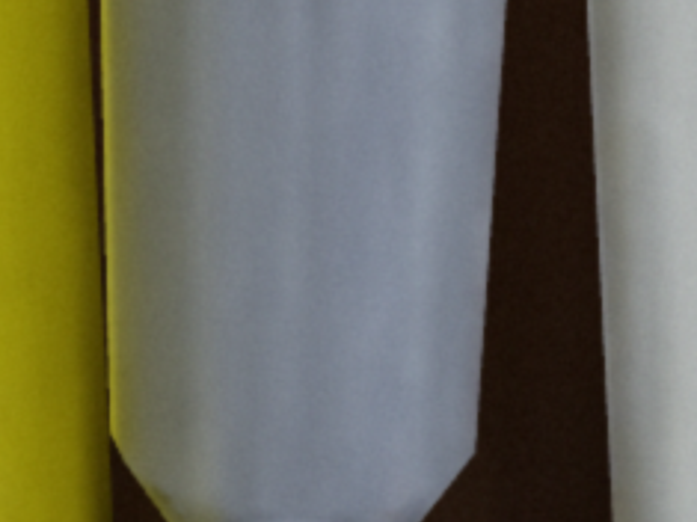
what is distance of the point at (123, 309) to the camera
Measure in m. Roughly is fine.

0.09 m.

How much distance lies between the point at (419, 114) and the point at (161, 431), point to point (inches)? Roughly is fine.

1 in.

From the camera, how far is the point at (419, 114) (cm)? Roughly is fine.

8 cm.

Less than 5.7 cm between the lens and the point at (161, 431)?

No.

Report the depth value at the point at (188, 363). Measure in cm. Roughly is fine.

8 cm.

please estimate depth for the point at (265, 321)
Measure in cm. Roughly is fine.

8 cm.

